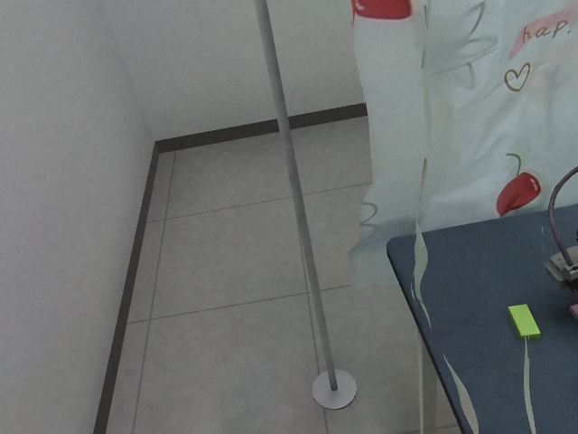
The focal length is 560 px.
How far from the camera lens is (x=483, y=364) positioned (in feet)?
2.88

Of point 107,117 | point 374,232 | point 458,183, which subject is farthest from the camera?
point 107,117

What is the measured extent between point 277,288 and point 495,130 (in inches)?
48.99

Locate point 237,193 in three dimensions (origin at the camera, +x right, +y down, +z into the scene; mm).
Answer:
(-240, -108, 2615)

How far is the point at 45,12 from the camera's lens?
1.87m

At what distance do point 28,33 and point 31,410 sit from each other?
110.7cm

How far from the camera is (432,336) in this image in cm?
93.5

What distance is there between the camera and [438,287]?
1.02m

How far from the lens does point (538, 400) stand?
0.82m

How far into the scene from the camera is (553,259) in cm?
85.2

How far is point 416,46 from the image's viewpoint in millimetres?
869

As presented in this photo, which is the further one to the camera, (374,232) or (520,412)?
(374,232)

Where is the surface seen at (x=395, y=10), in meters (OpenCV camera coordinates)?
(0.160, -0.310, 0.836)

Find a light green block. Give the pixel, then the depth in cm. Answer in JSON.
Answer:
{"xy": [518, 316], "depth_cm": 92.2}

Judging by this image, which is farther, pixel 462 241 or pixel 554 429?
pixel 462 241

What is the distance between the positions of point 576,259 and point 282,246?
1520 millimetres

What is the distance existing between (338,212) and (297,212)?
1144mm

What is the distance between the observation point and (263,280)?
7.047ft
